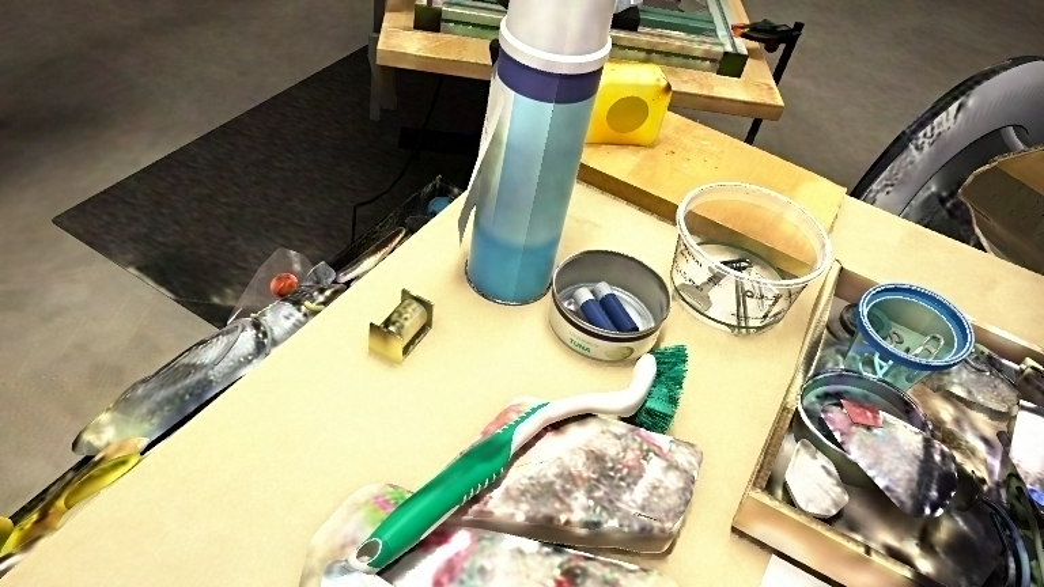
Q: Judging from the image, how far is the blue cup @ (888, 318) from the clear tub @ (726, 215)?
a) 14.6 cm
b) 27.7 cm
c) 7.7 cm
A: a)
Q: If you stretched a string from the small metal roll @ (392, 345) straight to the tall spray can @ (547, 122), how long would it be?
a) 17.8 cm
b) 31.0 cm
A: a)
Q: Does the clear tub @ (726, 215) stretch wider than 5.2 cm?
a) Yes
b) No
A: a)
